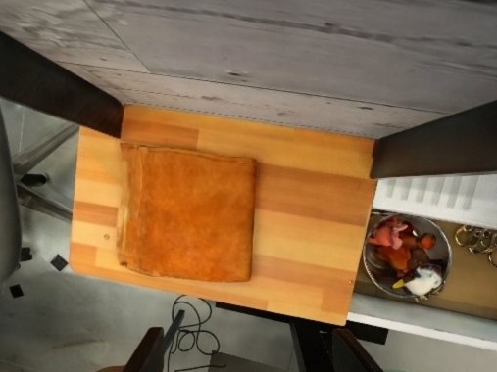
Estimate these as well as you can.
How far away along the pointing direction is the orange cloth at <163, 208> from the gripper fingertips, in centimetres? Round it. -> 20 cm
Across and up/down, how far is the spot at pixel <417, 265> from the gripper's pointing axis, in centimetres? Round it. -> right: 26 cm, then down: 2 cm
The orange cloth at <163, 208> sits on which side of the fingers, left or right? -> left
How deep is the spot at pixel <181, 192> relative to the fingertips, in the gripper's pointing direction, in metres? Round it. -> 0.19 m
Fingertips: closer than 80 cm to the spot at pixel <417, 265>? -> yep
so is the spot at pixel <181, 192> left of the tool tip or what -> yep
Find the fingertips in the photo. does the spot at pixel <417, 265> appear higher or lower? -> higher
